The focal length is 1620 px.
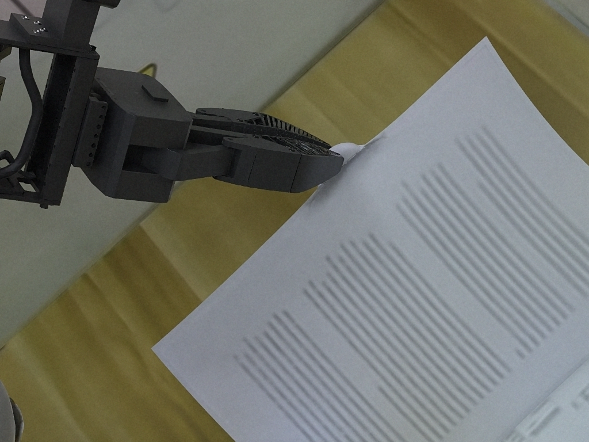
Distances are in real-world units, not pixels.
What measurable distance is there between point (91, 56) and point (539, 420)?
0.398 meters

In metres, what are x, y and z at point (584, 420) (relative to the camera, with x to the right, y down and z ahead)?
(0.193, 0.133, 1.083)

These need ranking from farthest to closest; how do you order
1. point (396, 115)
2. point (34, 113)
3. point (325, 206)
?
1. point (396, 115)
2. point (325, 206)
3. point (34, 113)

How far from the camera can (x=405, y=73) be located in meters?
1.293

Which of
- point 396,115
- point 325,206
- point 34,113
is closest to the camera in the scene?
point 34,113

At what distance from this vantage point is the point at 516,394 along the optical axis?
109.9cm

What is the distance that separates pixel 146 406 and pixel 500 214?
13.20 inches

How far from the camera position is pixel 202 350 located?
1.069 meters

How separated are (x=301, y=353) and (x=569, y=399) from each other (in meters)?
0.184

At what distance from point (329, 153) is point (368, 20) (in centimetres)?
31.8

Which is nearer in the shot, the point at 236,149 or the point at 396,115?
the point at 236,149

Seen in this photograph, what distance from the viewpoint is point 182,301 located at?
1.282 metres

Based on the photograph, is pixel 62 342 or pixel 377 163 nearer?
pixel 377 163

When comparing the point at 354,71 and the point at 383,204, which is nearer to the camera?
the point at 383,204

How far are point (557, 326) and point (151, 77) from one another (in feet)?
1.054

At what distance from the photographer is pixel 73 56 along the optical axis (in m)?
0.929

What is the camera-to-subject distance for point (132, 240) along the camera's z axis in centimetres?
133.1

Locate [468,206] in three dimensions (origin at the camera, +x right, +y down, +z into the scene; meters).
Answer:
(0.116, -0.010, 1.080)

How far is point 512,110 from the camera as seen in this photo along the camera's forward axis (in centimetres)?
107.8

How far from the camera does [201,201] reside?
4.330ft

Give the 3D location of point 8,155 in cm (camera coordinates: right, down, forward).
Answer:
(-16.9, -3.9, 96.1)

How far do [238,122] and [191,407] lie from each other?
0.947 ft

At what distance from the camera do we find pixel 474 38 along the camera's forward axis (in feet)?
4.201
